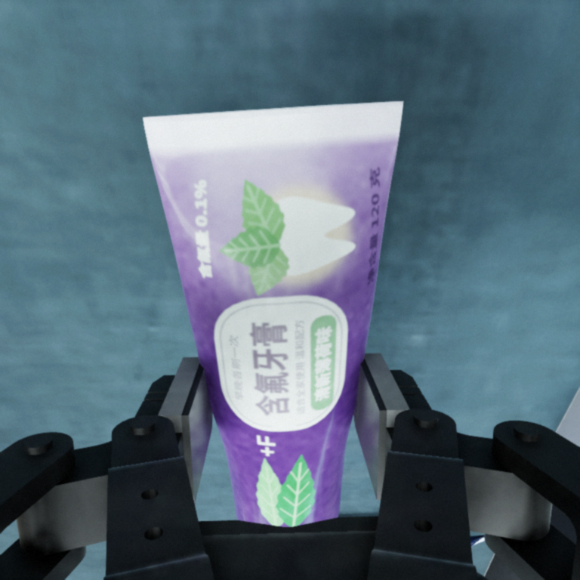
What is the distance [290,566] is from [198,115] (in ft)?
0.271

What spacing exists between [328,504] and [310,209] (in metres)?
0.095

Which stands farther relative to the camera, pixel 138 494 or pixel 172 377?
pixel 172 377

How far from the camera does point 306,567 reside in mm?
77

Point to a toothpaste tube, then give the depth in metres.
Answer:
(283, 358), 0.134 metres

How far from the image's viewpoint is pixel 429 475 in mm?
87

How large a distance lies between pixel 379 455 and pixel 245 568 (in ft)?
0.175

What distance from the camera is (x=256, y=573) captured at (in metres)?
0.076

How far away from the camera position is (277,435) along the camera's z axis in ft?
0.482

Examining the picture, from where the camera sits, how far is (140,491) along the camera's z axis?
0.084m

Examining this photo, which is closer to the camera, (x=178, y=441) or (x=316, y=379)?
(x=178, y=441)

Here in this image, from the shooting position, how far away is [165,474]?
8.8 cm

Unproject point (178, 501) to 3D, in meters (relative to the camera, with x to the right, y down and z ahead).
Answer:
(-0.016, 0.031, 0.082)

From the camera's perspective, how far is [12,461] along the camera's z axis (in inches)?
4.01

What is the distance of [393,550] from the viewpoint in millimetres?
71

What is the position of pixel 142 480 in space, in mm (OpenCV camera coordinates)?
(-23, 29, 87)

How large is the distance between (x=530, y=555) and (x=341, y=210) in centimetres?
7.6

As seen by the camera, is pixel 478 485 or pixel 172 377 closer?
pixel 478 485
